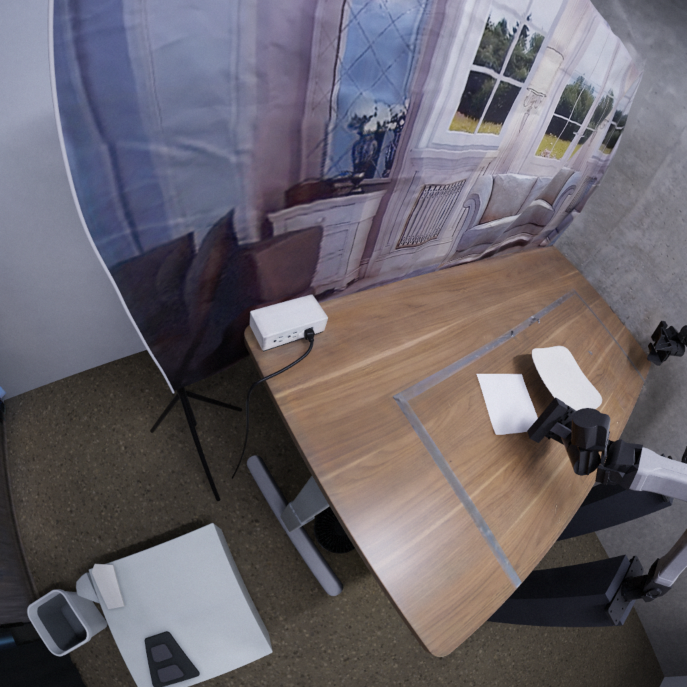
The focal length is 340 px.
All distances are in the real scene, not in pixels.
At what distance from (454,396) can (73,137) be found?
2.533ft

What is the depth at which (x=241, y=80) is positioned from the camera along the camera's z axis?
0.960ft

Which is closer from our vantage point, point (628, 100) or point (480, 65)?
point (480, 65)

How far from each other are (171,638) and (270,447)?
2.897ft

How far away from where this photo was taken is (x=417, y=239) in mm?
753

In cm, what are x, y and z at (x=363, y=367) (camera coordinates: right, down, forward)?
(4.0, 4.8, 68.1)

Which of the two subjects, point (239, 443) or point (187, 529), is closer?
point (187, 529)

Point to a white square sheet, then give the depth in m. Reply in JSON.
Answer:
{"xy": [509, 408], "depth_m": 0.711}

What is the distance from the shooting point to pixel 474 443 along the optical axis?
2.090 ft

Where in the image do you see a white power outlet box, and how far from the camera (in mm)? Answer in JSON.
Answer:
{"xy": [302, 310], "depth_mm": 665}

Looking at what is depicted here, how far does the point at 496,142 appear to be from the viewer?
578 mm

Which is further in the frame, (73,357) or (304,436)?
(73,357)

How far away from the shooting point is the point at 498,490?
58.4cm

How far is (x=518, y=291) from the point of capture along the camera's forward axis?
1.011 m

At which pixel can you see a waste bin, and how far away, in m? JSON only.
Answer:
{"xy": [84, 614], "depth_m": 0.644}

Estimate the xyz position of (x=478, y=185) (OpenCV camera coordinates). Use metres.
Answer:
(0.317, -0.371, 0.691)

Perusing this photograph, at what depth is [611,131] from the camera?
0.779m

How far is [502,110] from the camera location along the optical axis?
50.0cm

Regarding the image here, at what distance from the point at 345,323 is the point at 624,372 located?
107.7cm

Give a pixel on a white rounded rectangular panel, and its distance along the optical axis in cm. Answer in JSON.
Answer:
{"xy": [561, 372], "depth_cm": 75.9}

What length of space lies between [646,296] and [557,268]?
0.449 meters
